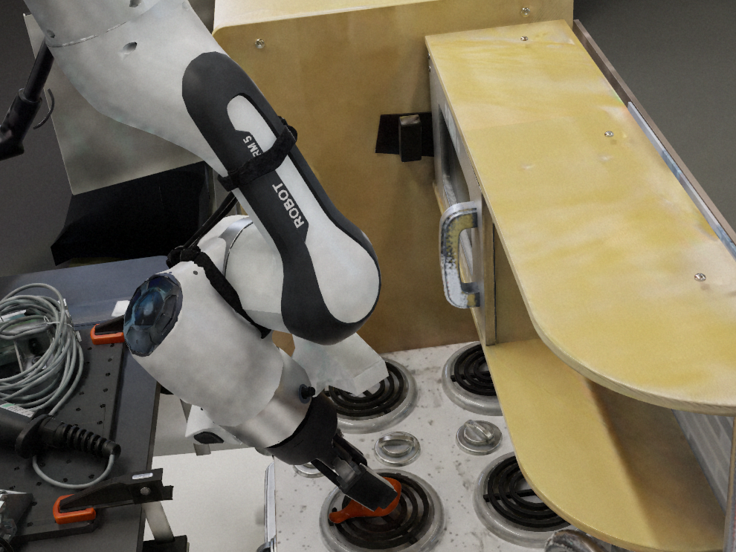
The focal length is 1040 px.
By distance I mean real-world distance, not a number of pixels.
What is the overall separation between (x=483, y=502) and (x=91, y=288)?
0.539m

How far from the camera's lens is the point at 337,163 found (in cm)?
118.4

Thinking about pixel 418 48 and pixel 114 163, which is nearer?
pixel 418 48

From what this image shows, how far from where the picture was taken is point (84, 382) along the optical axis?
110.5 cm

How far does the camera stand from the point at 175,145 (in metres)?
1.399

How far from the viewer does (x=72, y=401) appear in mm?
1082

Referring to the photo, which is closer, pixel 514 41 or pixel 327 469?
pixel 327 469

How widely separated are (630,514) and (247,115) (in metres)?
0.410

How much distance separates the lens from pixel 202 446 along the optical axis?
1.266 metres

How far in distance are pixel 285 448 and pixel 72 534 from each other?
0.686ft

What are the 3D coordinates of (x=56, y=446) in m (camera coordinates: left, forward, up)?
(0.303, 1.011, -0.166)

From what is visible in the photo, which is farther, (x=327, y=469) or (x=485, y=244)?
(x=327, y=469)

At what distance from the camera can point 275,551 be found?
112.4cm

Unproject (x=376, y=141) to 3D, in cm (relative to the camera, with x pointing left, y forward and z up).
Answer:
(-1.0, 117.1, 15.1)

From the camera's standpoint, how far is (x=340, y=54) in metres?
1.111

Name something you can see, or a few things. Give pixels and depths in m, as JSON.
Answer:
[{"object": "coiled grey cable", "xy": [60, 362], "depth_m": 1.094}, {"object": "hob knob", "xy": [404, 443], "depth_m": 1.184}]

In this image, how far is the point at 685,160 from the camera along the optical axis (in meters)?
2.801

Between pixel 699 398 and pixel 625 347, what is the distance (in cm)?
6.1
